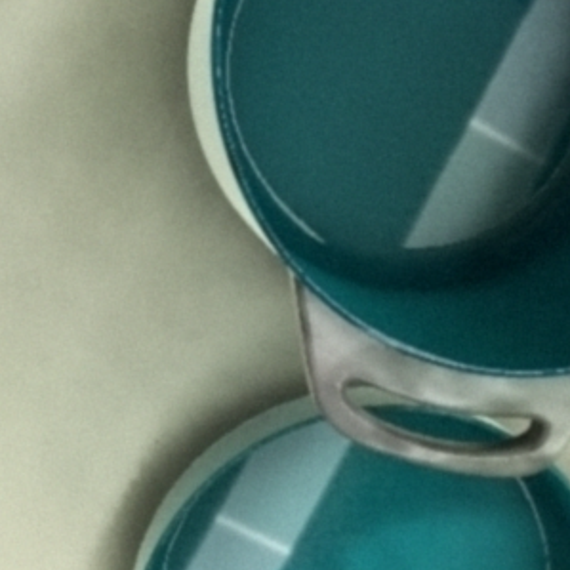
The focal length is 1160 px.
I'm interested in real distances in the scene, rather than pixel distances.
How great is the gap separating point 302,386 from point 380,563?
0.050 metres

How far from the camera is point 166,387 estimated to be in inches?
11.16

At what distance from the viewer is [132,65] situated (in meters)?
0.271

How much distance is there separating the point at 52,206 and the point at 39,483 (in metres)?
0.068

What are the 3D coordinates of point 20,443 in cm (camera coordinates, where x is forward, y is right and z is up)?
(28.0, -6.5, -3.9)

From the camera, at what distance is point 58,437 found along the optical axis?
0.281 m

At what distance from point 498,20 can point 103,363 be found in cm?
12.5

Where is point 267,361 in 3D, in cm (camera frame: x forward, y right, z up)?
(28.6, -0.4, -1.9)

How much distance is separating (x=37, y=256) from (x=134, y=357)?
0.034m

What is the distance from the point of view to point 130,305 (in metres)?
0.279

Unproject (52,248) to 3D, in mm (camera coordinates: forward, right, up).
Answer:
(274, -55, 9)

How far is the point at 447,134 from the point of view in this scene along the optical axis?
28.3 cm

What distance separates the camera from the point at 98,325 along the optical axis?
279 mm

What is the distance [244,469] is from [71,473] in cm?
4.3

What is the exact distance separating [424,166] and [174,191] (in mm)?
60

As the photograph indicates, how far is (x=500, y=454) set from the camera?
0.209m

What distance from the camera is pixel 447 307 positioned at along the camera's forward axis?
261mm

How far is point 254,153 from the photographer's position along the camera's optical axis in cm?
27.7
